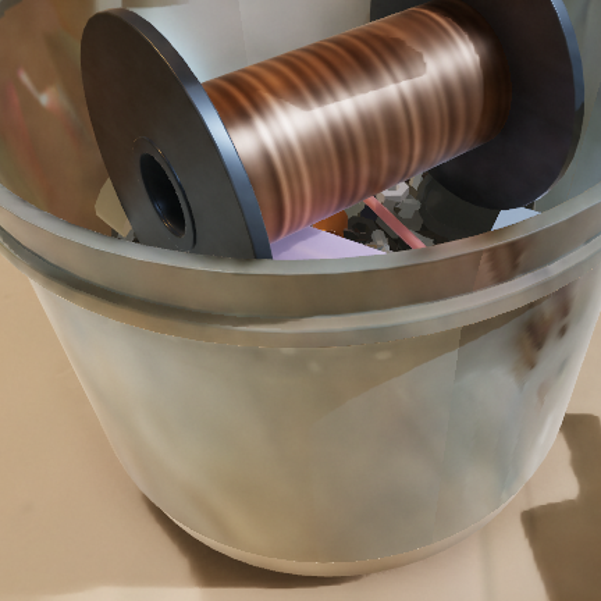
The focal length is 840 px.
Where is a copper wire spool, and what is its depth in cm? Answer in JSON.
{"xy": [267, 146], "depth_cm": 12.2}
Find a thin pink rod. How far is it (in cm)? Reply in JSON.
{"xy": [409, 235], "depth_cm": 16.1}
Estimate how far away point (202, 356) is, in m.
0.105
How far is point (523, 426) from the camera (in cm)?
13.4
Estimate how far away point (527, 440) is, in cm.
14.0
